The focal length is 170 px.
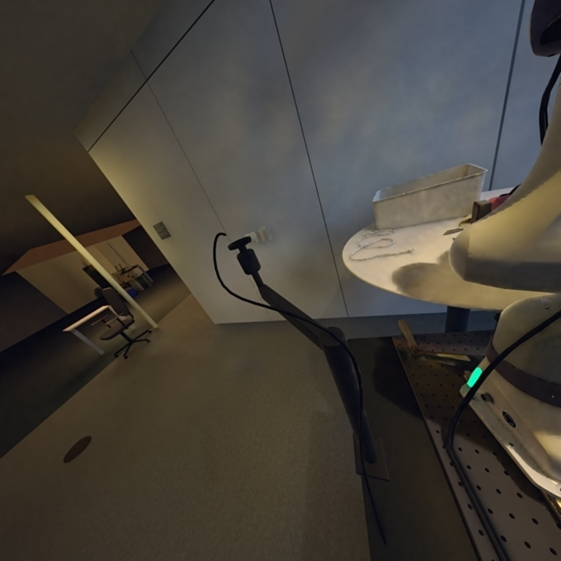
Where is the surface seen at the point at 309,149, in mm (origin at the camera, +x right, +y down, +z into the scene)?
(202, -919, 1196)

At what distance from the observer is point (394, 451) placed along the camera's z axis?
1.246 ft

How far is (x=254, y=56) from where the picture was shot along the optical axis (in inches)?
40.51

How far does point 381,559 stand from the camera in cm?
28.5

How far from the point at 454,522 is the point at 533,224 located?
0.485 metres

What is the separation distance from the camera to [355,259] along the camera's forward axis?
733mm

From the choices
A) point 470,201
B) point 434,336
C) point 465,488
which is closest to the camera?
point 465,488

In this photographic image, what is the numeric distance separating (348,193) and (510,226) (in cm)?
121.6

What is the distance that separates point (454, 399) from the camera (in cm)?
40.8

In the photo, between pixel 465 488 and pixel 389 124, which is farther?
pixel 389 124

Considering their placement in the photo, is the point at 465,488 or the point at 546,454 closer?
the point at 546,454

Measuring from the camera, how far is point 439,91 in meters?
0.901

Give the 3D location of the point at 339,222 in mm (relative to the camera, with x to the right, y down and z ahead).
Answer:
(484, -475, 1401)

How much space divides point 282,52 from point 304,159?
533mm

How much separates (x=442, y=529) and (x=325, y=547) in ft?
3.222

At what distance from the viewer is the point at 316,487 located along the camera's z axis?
963 millimetres

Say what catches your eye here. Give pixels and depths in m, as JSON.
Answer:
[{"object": "light grey basket", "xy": [390, 205], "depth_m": 0.819}]

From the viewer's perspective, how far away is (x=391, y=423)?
1.373 ft
